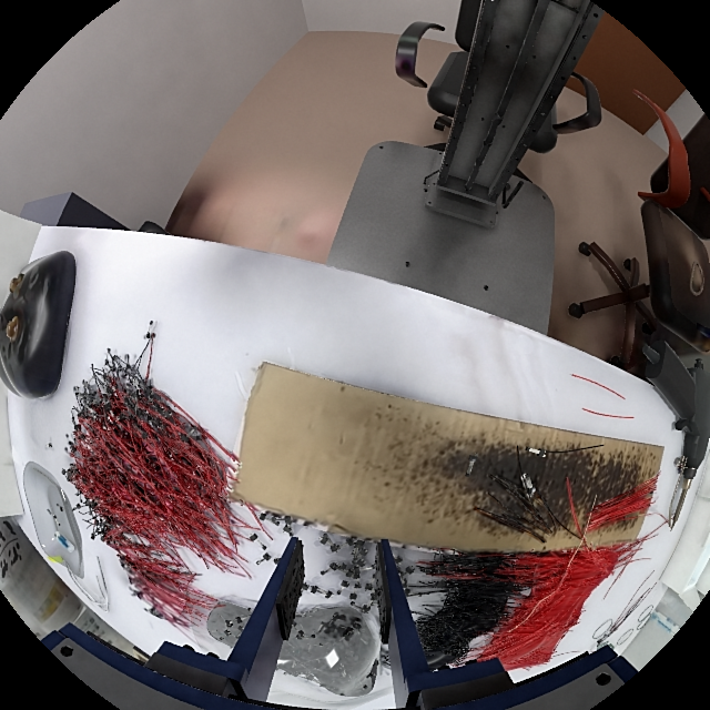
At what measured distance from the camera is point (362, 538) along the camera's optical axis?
7.51 inches

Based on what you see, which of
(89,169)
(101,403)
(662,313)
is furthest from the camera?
(89,169)

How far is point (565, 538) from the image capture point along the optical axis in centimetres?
17.5

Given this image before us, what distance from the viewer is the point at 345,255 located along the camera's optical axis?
602 millimetres

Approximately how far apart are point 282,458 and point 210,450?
0.209 feet

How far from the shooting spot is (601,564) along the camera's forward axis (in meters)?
0.163

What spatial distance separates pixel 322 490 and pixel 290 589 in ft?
0.341

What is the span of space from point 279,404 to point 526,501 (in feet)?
0.672

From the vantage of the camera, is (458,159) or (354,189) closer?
(458,159)

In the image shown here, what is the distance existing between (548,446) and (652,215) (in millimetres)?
938

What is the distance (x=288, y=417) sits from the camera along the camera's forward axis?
20.1 cm

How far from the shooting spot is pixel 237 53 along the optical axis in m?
0.859

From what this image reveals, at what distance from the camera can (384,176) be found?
24.23 inches

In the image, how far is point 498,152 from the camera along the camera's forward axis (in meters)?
0.425

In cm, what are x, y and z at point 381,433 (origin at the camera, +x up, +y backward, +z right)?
(-5.3, -19.5, 1.8)

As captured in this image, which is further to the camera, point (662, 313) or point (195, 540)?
point (662, 313)

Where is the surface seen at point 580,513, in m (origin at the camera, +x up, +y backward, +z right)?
(-0.139, -0.177, 0.198)
